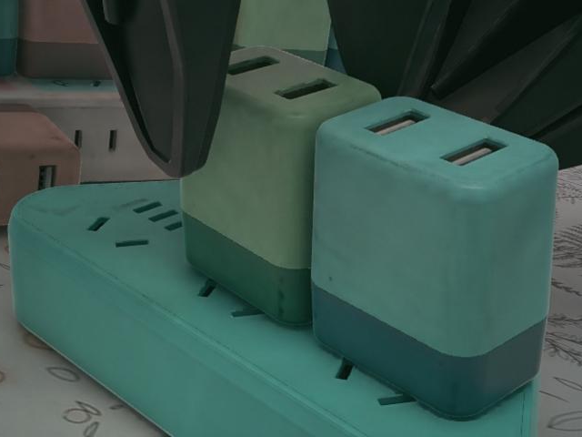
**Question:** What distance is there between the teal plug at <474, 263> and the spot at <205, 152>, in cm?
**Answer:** Looks like 5.4cm.

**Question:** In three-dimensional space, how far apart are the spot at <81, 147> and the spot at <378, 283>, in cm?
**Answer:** roughly 21.5cm

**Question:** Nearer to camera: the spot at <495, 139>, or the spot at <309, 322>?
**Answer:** The spot at <495, 139> sits closer.

